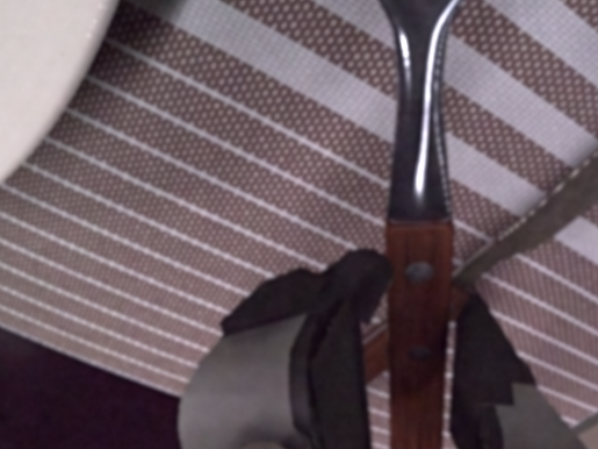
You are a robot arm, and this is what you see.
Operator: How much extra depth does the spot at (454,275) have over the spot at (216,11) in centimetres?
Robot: 4.3 centimetres
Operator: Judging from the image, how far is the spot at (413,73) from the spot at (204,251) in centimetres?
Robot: 11.7 centimetres
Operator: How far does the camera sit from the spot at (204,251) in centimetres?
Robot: 19.0 centimetres
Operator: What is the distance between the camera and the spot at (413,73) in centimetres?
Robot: 8.8 centimetres
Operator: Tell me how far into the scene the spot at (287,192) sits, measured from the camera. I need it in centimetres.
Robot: 17.2 centimetres
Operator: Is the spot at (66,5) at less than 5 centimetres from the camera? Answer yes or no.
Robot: no
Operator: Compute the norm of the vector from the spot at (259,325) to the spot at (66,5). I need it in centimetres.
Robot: 6.7 centimetres
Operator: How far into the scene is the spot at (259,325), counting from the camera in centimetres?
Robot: 8.9 centimetres
